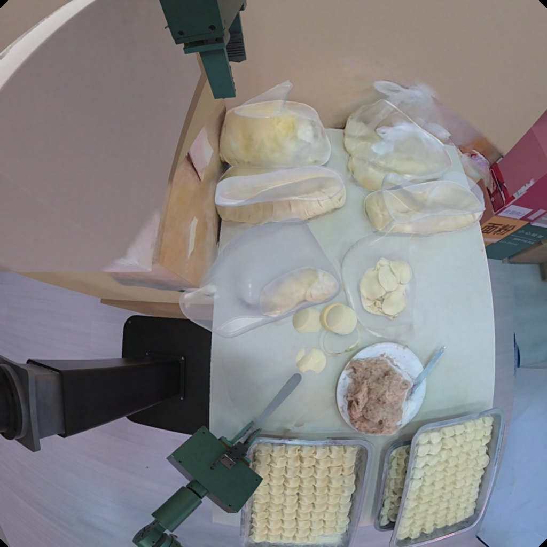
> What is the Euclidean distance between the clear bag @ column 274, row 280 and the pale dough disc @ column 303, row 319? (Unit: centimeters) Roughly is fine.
Approx. 14 cm.
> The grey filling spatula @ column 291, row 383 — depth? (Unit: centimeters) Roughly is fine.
Approx. 55 cm.
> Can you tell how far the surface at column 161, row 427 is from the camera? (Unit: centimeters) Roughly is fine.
Approx. 86 cm.
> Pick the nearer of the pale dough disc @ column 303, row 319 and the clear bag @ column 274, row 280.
The clear bag.
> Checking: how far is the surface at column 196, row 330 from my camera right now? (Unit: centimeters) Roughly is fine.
Approx. 96 cm.
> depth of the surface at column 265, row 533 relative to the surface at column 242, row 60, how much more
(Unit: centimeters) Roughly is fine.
Approx. 18 cm.
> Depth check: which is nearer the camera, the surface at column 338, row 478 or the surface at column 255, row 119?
The surface at column 338, row 478.
